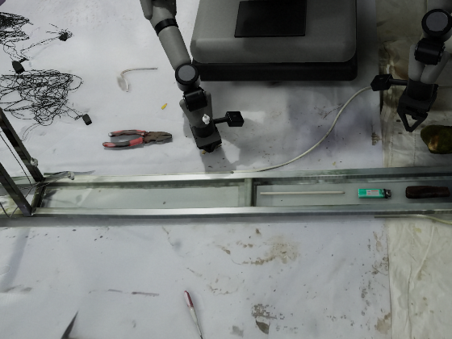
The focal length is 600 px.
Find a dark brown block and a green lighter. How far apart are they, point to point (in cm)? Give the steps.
Dark brown block: pixel (430, 193), depth ≈ 148.9 cm
Green lighter: pixel (380, 194), depth ≈ 152.3 cm
Gap in the image plane ≈ 11.3 cm
Depth gap = 152.3 - 148.9 = 3.4 cm
Total distance = √(gap in the image plane² + depth gap²) = √(11.3² + 3.4²) = 11.8 cm
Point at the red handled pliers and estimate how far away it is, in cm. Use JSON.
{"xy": [146, 136], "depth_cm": 177.4}
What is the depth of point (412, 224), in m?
1.471
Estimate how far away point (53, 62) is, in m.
2.079
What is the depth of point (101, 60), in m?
2.041
